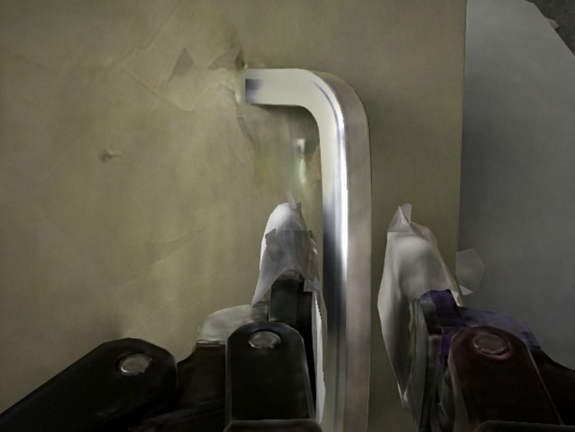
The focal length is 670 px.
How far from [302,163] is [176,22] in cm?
4.9

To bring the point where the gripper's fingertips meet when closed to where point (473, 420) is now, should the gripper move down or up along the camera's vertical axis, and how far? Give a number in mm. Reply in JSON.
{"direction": "down", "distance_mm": 18}

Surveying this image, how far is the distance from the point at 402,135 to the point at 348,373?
0.282 feet

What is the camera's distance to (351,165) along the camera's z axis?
0.452 feet

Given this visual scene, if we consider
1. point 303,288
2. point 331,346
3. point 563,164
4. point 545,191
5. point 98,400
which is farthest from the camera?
point 563,164

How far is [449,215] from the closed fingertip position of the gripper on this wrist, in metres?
0.086

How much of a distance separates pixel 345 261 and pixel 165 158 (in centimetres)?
4.4

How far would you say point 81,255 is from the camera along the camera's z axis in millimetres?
129

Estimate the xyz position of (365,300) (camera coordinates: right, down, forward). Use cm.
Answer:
(1.7, 1.8, 14.3)

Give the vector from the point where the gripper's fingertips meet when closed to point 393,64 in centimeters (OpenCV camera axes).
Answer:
(1.8, -5.3, 4.6)

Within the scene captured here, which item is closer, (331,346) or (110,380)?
(110,380)

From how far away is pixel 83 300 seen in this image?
13.0 cm

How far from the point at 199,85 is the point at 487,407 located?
9.2cm

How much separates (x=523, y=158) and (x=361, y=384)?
2.073ft

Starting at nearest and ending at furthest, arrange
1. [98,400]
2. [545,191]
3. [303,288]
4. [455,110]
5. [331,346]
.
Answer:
[98,400] < [303,288] < [331,346] < [455,110] < [545,191]

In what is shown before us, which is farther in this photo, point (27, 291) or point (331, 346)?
point (331, 346)

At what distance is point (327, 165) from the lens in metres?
0.140

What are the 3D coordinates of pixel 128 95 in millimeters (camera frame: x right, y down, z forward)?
(-32, -24, 134)

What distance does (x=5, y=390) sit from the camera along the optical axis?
4.76 inches

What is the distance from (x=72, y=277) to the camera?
0.128m

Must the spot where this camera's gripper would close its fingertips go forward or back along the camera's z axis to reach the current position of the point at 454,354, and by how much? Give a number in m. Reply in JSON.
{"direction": "back", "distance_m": 0.051}

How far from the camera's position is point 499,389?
0.089 meters

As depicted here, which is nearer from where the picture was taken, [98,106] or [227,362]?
[227,362]

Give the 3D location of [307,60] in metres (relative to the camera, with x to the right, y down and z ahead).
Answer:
(0.005, -0.040, 0.170)

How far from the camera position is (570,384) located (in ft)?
0.324

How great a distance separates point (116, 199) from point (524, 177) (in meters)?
0.628

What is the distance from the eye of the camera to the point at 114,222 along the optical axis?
0.134 meters
